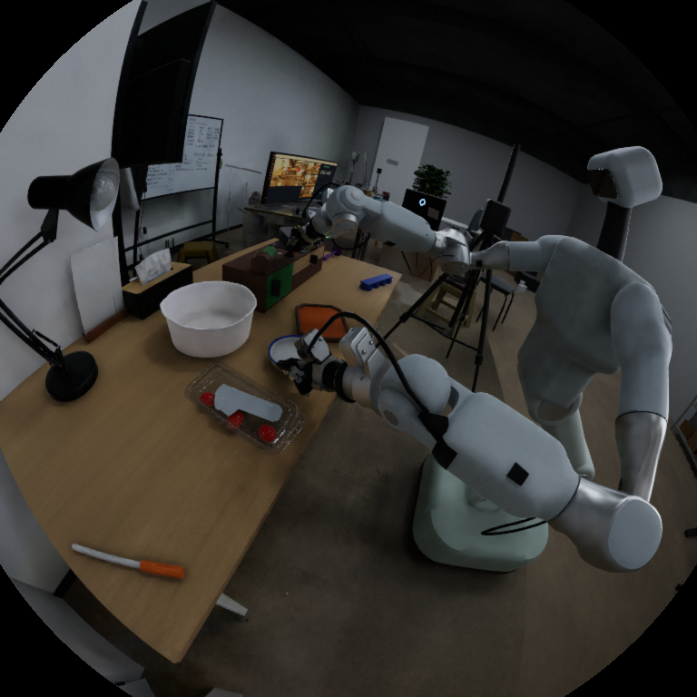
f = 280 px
Of the black desk lamp located at (92,181) and the clear plastic tray located at (254,413), the more remote from the camera is the clear plastic tray.
The white round bowl located at (204,314) sits 68.9cm from the camera.
The distance from the camera to the white tissue located at (154,264) comes out to 66.0cm.
The distance from the camera to point (340,431) comes out to 138.4cm.
The tissue box located at (133,285) and point (155,366) differ in depth, and the closer of them is point (155,366).
In terms of distance to the camera, between point (502,395) and point (60,302) the larger belongs to point (502,395).
